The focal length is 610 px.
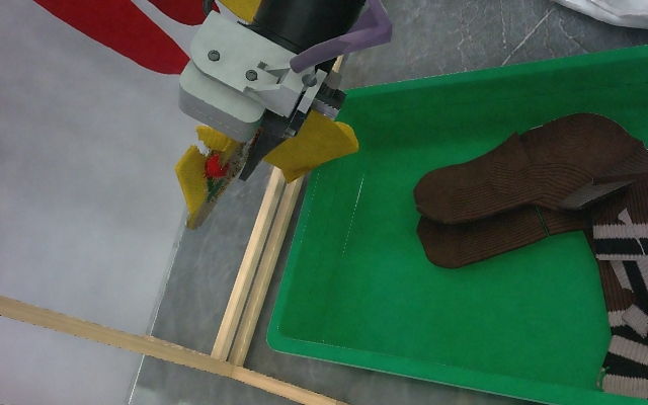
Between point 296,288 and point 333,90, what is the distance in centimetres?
22.3

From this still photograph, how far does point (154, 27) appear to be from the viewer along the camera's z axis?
560 millimetres

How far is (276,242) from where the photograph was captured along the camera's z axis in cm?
60.3

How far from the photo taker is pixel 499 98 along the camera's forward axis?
1.636ft

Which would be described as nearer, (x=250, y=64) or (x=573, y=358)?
(x=250, y=64)

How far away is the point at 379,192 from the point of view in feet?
1.882

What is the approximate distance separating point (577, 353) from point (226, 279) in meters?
0.362

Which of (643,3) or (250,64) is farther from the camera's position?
(643,3)

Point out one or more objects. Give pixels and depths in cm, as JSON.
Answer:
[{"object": "wooden rack", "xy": [217, 366], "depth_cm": 54.3}, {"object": "brown sock", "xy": [565, 183], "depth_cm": 45.4}]

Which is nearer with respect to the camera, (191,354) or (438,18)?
(191,354)

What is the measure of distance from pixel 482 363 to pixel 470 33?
318 mm

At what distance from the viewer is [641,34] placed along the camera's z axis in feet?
1.604

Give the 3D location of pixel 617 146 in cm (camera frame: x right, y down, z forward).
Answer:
(21.6, -4.1, 44.7)

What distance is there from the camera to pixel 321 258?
544 millimetres

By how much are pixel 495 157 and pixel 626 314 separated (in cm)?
16.2

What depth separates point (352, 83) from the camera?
659 millimetres

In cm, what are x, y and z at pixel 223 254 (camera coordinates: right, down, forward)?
(-11.1, 5.7, 66.7)

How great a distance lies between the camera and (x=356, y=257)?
55.8cm
